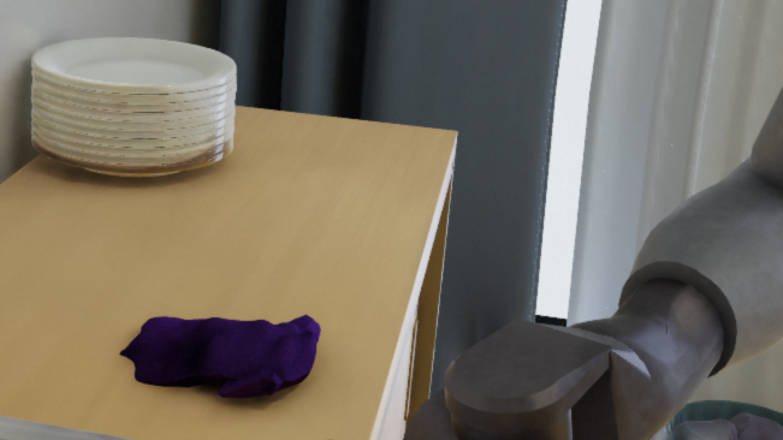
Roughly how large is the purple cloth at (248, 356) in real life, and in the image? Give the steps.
Physical size ≈ 13.0 cm
Opposite edges: (126, 357), (314, 356)
Size in the image = √((314 - 126)² + (357 - 356)²) = 188 px
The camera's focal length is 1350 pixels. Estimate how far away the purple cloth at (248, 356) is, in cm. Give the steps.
Distance = focal length × physical size / size in the image = 1350 × 13.0 / 188 = 93.4 cm
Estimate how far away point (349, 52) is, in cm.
191.8
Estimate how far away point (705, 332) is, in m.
0.715
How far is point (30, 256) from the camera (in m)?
1.094
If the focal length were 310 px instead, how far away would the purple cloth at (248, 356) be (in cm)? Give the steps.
Distance = focal length × physical size / size in the image = 310 × 13.0 / 188 = 21.4 cm
